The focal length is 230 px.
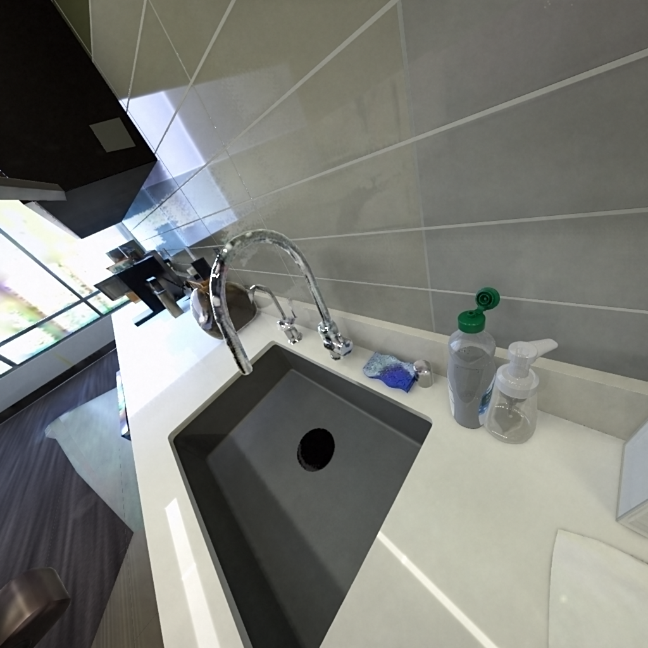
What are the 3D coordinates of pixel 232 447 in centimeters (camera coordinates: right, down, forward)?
(-29.3, 39.7, 72.5)

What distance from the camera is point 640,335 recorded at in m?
0.240

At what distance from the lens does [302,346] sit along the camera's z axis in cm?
71.4

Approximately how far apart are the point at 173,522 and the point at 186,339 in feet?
2.608

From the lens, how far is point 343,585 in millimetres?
413

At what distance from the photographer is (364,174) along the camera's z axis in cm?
31.9

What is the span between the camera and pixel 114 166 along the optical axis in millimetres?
653

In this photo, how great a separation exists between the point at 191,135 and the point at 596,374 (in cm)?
85.5

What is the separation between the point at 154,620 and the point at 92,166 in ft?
5.998

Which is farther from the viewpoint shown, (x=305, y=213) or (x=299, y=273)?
(x=299, y=273)

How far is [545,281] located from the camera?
0.863 feet

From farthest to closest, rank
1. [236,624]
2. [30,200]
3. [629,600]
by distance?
[30,200], [236,624], [629,600]

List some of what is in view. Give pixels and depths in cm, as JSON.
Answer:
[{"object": "blue scrubber", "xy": [391, 374], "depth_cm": 49.5}, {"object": "dish soap bottle", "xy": [477, 383], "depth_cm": 30.2}, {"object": "clear soap pump bottle", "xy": [511, 393], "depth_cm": 28.9}]

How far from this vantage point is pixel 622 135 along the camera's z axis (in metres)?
0.171

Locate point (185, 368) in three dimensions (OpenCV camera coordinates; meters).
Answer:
(-0.535, 0.173, 0.875)

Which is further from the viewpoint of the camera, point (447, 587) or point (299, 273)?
point (299, 273)

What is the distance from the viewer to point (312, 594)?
41.9 centimetres

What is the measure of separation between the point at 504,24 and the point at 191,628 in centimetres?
75.4
